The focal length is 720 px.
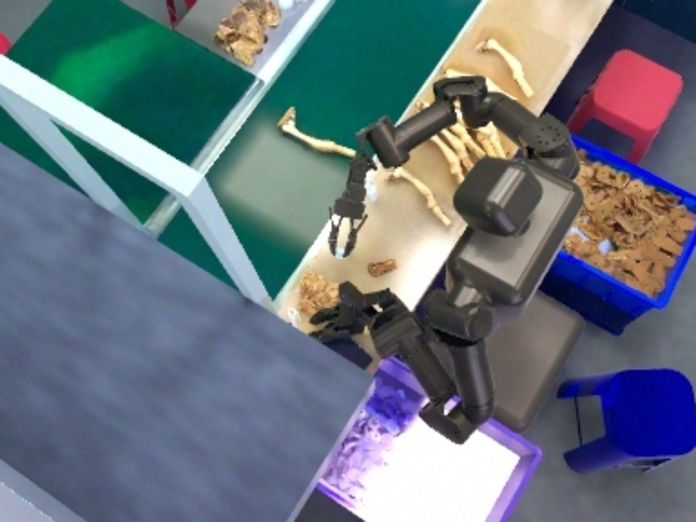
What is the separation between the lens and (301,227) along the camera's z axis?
207.4cm

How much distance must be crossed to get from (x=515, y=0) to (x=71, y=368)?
169.0cm

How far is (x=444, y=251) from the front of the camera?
203.5 centimetres

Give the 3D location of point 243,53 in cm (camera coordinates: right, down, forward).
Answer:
(-31.9, -63.6, 222.6)

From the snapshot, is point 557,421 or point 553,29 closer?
point 553,29

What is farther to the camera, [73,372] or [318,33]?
[318,33]

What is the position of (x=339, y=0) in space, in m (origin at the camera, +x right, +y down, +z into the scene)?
(-0.026, -0.826, 2.298)

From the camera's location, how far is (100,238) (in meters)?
1.78

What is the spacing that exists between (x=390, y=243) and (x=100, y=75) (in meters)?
1.05

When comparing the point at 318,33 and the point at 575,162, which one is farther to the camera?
the point at 318,33

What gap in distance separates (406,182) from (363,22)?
1.836 ft

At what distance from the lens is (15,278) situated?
1.75 meters

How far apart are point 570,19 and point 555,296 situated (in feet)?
3.32

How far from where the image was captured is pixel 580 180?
245.4 centimetres

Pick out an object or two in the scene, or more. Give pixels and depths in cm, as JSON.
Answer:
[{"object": "crate", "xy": [519, 472], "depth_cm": 202.9}, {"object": "blue stool", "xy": [651, 405], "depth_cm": 216.6}, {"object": "toy leg", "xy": [316, 145], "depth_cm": 211.4}, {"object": "red plastic stool", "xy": [644, 107], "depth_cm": 246.9}]

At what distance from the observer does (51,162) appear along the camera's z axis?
7.103 ft

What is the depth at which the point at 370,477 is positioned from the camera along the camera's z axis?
206.2cm

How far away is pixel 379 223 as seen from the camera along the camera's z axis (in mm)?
2066
